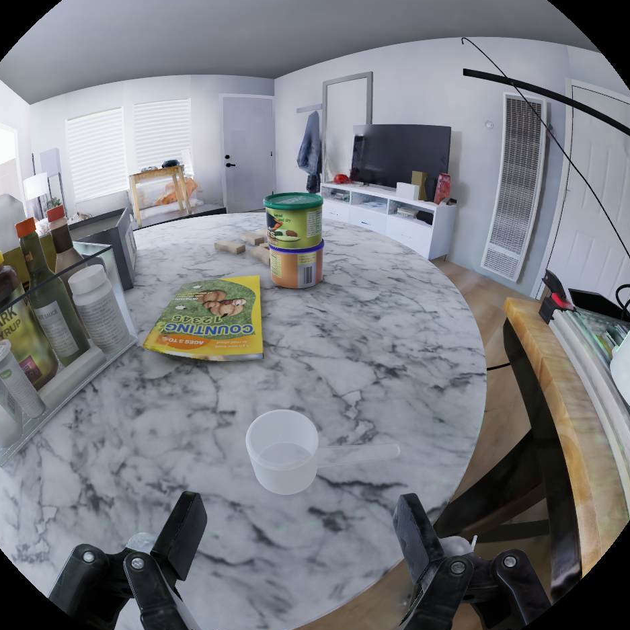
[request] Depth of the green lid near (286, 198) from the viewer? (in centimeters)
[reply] 37.1 centimeters
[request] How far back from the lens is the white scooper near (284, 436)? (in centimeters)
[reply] 15.0 centimeters
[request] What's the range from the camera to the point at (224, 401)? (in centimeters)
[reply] 22.7 centimeters
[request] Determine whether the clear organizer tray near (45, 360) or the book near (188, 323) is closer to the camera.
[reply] the clear organizer tray
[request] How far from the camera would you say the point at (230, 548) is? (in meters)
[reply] 0.121 meters
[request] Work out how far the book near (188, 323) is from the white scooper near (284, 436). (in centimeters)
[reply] 20.9 centimeters
